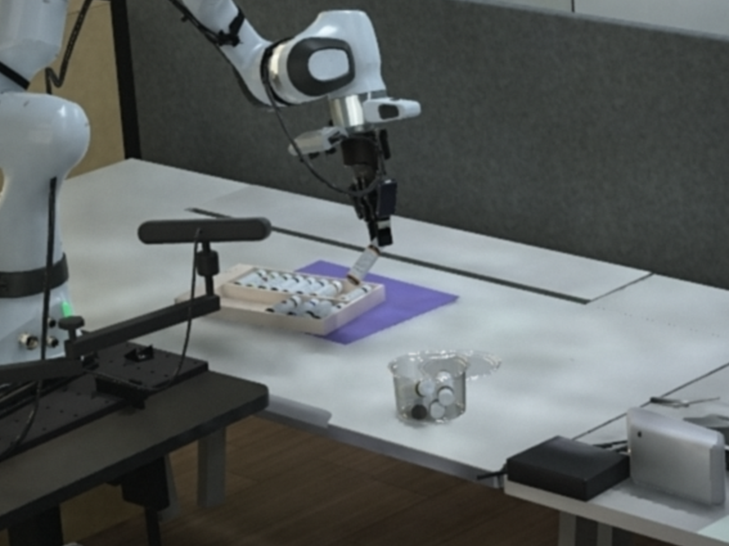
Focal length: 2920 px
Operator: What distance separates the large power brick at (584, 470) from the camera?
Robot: 3.85 m
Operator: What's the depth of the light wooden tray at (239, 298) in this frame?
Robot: 4.68 m
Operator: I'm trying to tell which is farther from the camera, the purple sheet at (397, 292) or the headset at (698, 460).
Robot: the purple sheet
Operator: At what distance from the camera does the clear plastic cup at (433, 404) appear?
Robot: 4.11 m
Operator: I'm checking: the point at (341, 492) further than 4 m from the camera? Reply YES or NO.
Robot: YES
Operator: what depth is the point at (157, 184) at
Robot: 5.35 m
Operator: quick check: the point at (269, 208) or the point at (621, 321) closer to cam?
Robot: the point at (621, 321)
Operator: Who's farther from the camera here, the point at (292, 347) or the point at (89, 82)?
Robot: the point at (89, 82)
